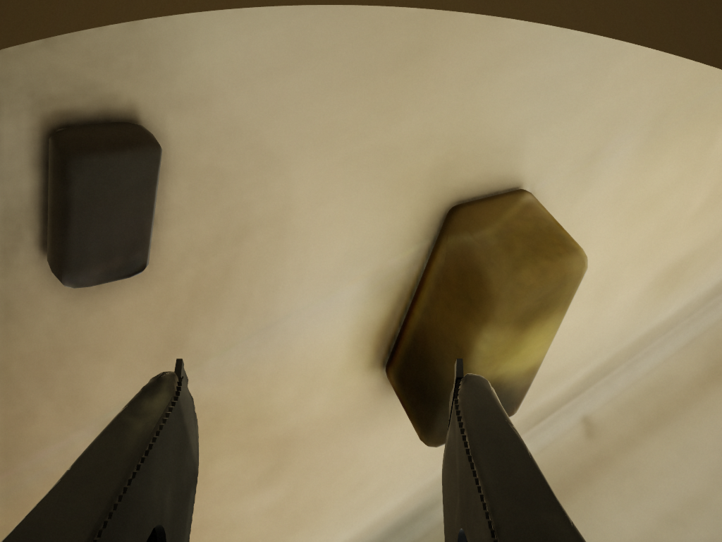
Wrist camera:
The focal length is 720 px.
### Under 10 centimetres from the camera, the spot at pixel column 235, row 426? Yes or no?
No.

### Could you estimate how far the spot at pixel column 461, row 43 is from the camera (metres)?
Looks like 0.186 metres.

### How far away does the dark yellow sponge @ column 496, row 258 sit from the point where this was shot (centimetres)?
21.2 centimetres from the camera.

